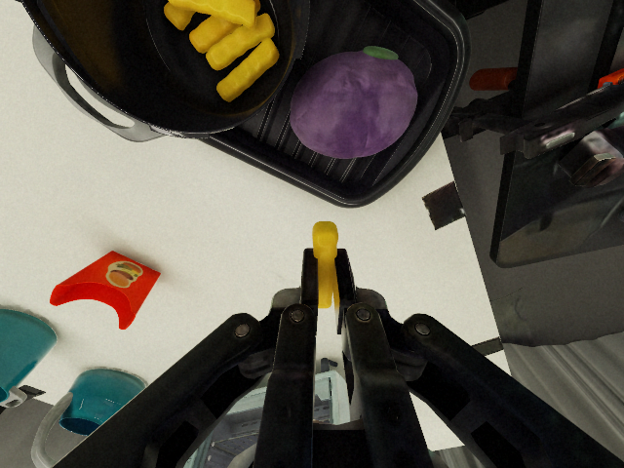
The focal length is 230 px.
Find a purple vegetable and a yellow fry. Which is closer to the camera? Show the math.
Purple vegetable: pixel (364, 91), depth ≈ 13.5 cm
Yellow fry: pixel (238, 44), depth ≈ 15.7 cm
Compare the depths: 13.5 < 15.7
Answer: purple vegetable
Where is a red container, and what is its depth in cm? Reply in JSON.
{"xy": [112, 281], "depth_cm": 25.1}
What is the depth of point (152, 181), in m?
0.231
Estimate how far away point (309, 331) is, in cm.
7.4
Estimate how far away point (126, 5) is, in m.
0.143
